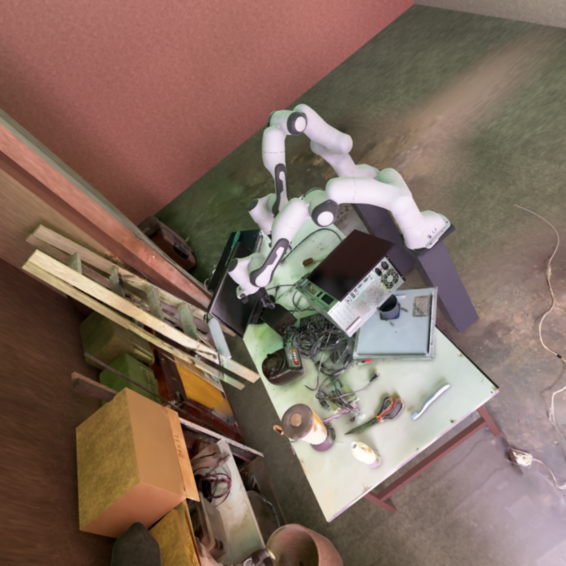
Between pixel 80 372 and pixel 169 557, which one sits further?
pixel 80 372

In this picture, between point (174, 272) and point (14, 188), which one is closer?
point (14, 188)

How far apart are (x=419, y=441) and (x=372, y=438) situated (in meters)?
0.184

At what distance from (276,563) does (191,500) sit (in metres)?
0.534

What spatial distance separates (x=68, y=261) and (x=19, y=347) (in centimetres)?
57.4

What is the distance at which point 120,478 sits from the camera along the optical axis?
179.3 cm

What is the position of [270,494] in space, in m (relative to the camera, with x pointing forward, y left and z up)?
(2.709, 0.075, -1.269)

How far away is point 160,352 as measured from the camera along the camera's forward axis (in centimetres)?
287.9

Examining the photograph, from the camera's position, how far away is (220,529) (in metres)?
2.267

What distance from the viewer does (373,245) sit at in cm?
200.0

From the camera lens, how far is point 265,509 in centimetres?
245.5

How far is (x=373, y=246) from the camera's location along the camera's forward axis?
1.994 meters

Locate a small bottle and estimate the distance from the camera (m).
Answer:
[370,454], 1.602 m

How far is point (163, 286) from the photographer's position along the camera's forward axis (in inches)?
127.23

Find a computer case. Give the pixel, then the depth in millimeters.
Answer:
(313, 295), 2057 millimeters

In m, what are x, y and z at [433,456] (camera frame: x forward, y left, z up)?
(2.176, -0.726, -0.838)

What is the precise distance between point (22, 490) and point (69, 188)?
5.664 feet

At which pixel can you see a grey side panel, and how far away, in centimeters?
(407, 333), 191.6 centimeters

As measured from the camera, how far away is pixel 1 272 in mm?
2546

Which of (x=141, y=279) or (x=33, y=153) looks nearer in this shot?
(x=33, y=153)
